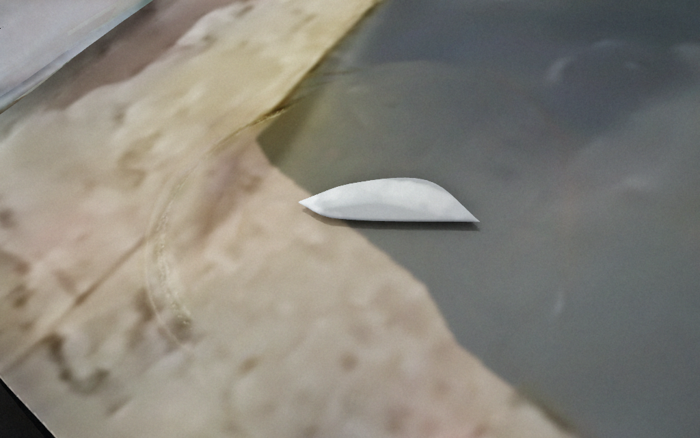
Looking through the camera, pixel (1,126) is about 24.8 centimeters away.
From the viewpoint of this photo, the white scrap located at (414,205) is 15.4 centimeters away.
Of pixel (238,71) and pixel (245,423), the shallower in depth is pixel (245,423).
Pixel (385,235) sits 15.5 centimeters from the camera.
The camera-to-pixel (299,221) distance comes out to 16.8 centimeters.
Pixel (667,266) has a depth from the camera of 12.7 centimeters.
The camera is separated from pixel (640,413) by 11.5 centimeters.
